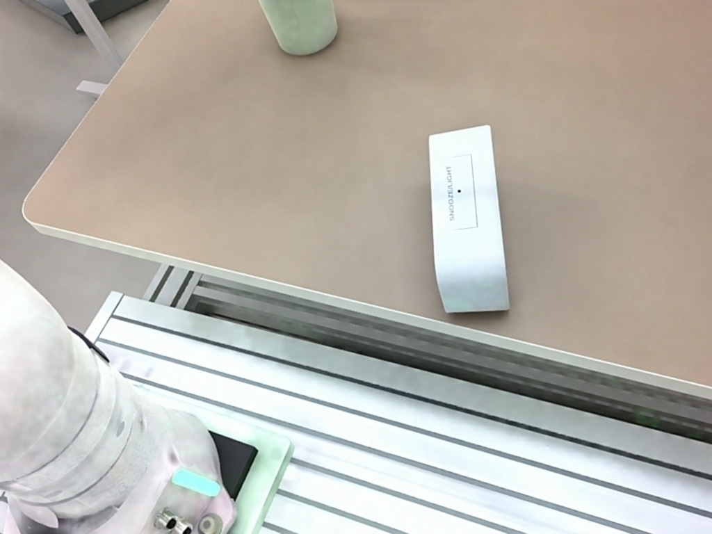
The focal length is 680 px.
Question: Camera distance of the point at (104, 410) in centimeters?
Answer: approx. 45.7 cm

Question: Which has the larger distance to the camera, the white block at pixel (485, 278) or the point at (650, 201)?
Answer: the point at (650, 201)

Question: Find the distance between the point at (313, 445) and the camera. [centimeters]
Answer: approx. 63.3 cm

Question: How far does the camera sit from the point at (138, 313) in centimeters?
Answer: approx. 76.1 cm

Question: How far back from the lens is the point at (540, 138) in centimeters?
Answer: approx. 58.8 cm

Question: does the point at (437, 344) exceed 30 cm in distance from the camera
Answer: yes

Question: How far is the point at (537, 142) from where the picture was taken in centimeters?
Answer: approx. 58.6 cm

